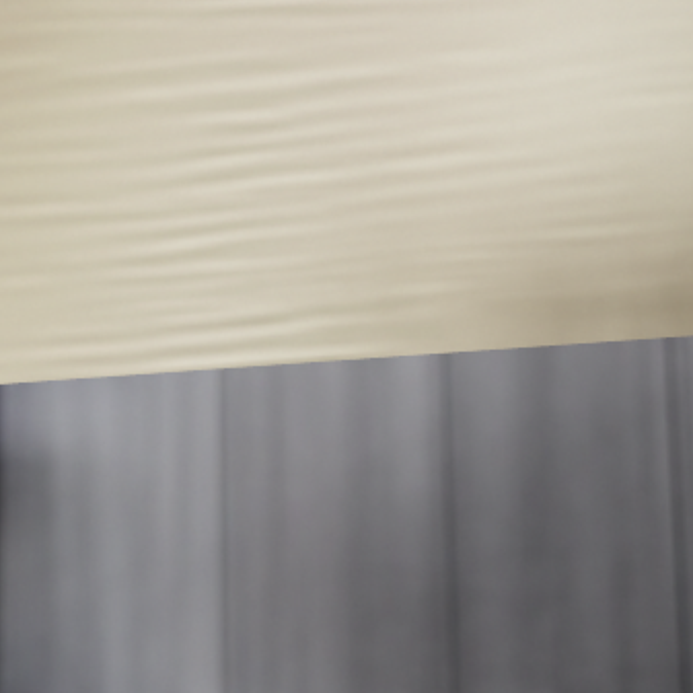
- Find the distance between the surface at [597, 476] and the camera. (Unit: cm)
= 106.0
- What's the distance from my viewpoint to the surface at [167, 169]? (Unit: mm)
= 339
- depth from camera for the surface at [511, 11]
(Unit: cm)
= 34.2
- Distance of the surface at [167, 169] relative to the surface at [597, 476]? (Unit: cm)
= 76.5
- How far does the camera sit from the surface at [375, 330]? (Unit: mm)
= 336
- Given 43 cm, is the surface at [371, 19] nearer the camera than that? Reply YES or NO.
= YES
